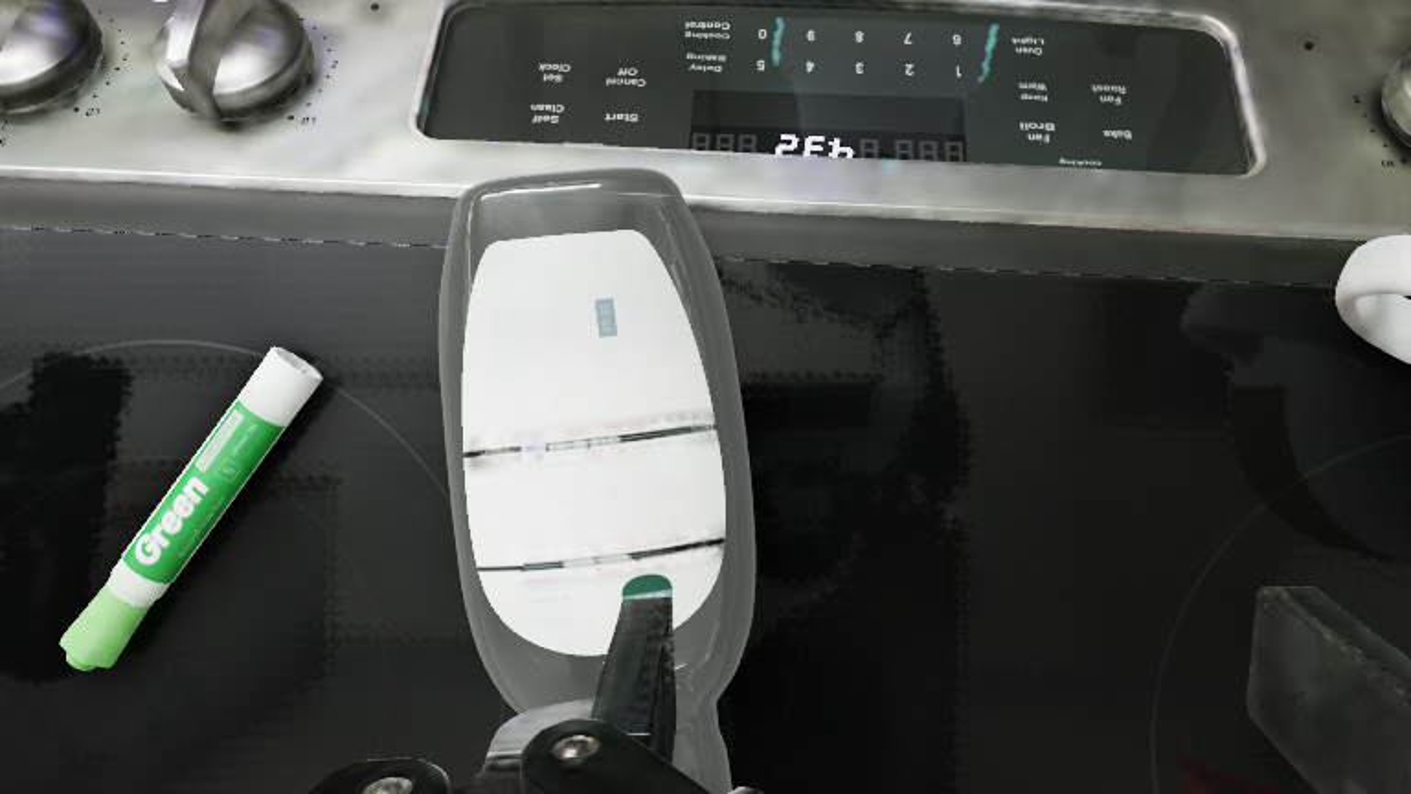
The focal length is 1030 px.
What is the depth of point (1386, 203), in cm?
33.3
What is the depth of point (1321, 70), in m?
0.361
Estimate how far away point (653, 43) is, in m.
0.380
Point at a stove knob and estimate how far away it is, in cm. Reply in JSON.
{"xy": [217, 54], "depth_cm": 34.0}
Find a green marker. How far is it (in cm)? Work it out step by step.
Pixel: (272, 399)
Opposite edges: (122, 600), (301, 358)
Apparent span = √((301 − 122)² + (600 − 358)²) = 301 px
Real span ≈ 9.4 cm
Distance from the camera = focal length × real span ÷ apparent span = 1030 × 9.4 ÷ 301 = 32.2 cm
